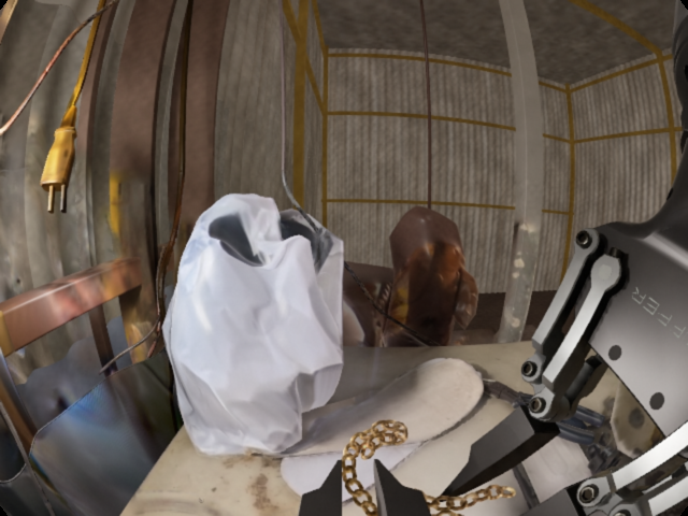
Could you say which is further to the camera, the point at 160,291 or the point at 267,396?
the point at 160,291

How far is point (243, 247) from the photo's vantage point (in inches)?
8.71

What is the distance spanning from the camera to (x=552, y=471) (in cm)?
15.8

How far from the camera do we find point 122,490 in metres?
0.161

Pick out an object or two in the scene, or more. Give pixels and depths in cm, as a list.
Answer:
- brown bag [454,295]: 48.7 cm
- white bag [284,310]: 18.9 cm
- dark cable [186,37]: 22.1 cm
- electrical plug [59,151]: 11.3 cm

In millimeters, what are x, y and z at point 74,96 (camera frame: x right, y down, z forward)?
(-195, -117, 123)

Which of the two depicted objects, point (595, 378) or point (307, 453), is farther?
point (307, 453)

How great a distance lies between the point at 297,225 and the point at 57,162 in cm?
21.7

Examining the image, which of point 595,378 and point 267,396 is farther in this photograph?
point 267,396

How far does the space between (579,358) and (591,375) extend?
0.060 feet

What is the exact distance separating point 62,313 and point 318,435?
0.246 m

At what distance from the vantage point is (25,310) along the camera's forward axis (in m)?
0.114

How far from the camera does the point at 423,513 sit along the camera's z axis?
0.059 m

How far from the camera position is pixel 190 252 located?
0.181 meters

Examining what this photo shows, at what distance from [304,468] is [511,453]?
0.614ft

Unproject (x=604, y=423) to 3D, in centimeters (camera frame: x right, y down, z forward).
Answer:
(28.4, 18.0, 19.0)

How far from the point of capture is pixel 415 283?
0.508m

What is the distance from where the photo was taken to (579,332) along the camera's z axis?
0.062 m
